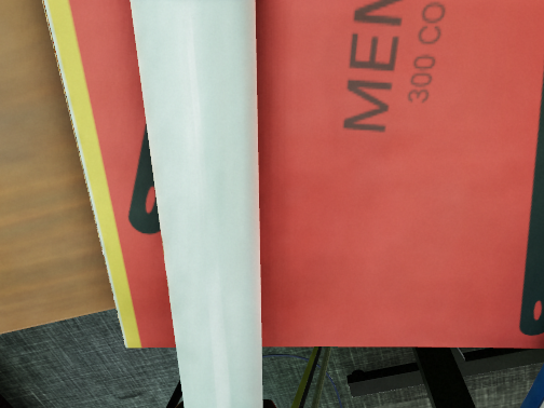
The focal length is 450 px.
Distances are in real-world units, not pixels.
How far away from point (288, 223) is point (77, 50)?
0.145 ft

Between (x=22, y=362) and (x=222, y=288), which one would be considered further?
(x=22, y=362)

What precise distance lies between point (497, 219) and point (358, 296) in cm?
3.0

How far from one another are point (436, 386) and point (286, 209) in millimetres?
953

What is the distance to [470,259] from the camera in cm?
8.7

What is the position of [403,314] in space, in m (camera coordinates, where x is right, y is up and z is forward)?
(0.028, -0.023, 0.095)

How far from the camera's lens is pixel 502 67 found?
69mm

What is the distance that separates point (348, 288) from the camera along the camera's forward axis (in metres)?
0.09

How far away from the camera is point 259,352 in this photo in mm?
77

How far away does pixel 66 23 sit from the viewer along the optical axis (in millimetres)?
66

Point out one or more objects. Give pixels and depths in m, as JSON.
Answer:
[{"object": "blue ended marker", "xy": [208, 175], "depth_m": 0.056}]

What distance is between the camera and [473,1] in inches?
2.53

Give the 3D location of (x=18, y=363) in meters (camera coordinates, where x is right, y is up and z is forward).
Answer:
(-0.687, -0.433, 1.211)

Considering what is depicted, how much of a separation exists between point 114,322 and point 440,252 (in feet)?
3.83

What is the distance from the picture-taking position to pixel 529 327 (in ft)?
0.32

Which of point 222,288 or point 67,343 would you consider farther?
point 67,343

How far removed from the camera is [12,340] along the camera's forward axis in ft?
3.83

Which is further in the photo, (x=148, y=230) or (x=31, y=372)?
(x=31, y=372)
